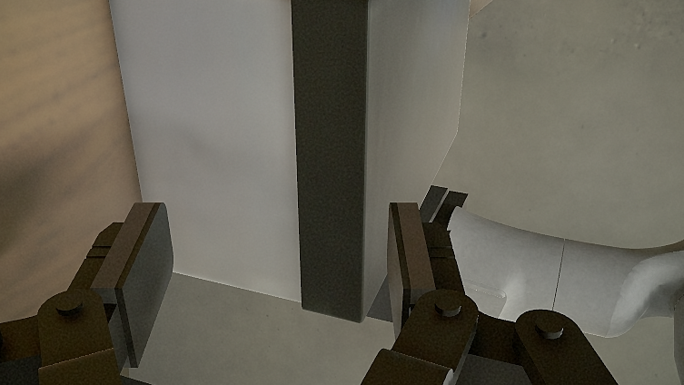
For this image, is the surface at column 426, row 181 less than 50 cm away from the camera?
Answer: yes
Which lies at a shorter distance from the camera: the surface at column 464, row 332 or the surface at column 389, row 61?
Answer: Looks like the surface at column 464, row 332.
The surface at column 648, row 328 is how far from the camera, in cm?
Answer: Close to 138.1 cm.
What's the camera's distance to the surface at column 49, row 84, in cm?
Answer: Roughly 19.1 cm from the viewpoint.
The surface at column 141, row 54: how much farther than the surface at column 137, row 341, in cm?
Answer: My estimate is 6.2 cm.
